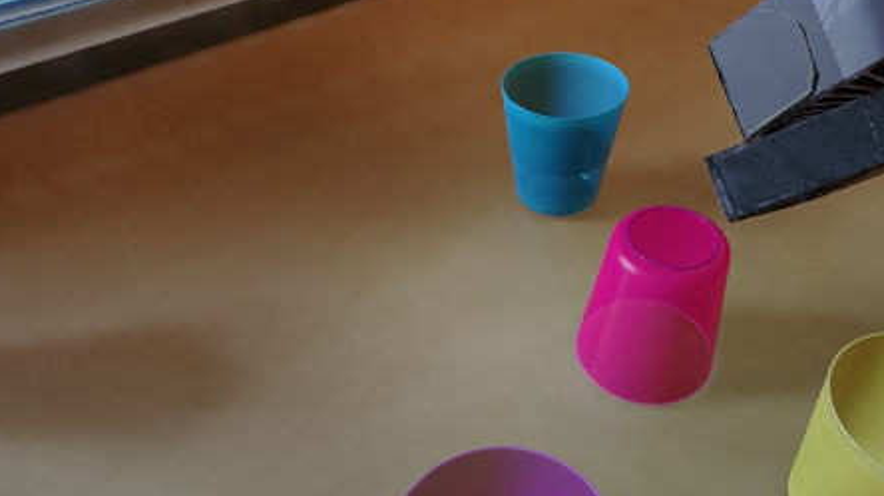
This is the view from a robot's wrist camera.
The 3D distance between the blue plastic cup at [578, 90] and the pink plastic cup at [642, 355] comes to 8.2 in.
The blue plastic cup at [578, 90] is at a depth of 17.4 in.
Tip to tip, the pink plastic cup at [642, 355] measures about 4.1 in.
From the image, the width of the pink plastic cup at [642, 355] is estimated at 2.5 in.
